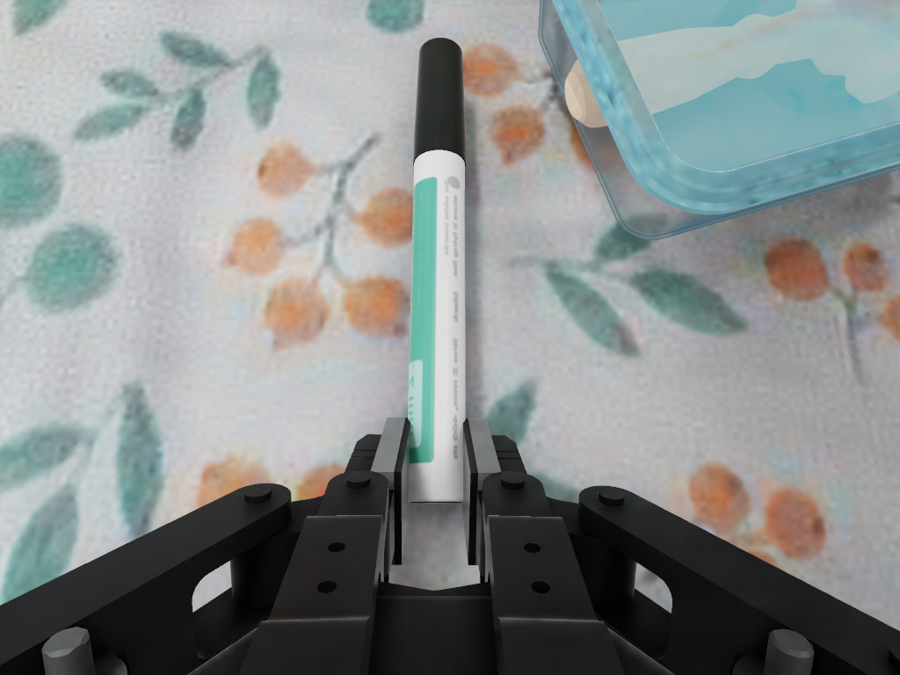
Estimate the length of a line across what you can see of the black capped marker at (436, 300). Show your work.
Physical span ≈ 10.0 cm
Endpoints: (436, 150), (436, 503)
Span in pixels = 503 - 150 = 353 px
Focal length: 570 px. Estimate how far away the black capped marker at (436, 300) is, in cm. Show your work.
Depth = focal length × physical span / span in pixels = 570 × 10.0 / 353 = 16.1 cm
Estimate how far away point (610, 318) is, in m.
0.19
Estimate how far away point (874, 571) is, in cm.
16.9
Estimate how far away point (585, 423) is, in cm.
17.7
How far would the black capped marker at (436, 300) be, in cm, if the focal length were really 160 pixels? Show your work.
Depth = focal length × physical span / span in pixels = 160 × 10.0 / 353 = 4.5 cm
